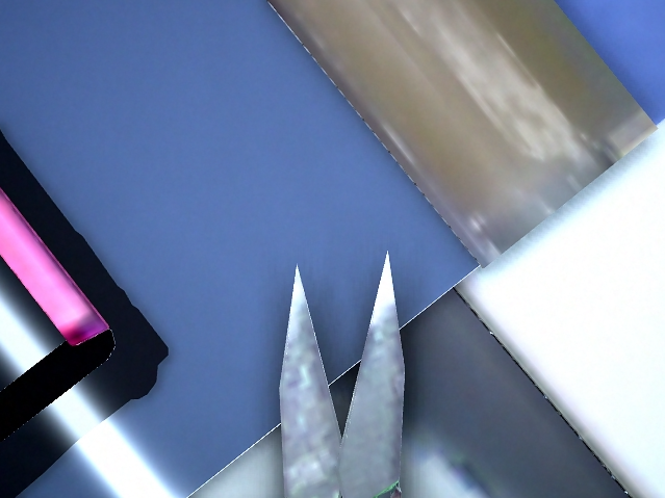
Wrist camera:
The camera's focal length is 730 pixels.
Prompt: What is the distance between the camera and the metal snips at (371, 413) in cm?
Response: 11.8

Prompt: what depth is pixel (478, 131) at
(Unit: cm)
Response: 12.4

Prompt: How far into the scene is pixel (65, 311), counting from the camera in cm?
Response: 12.1

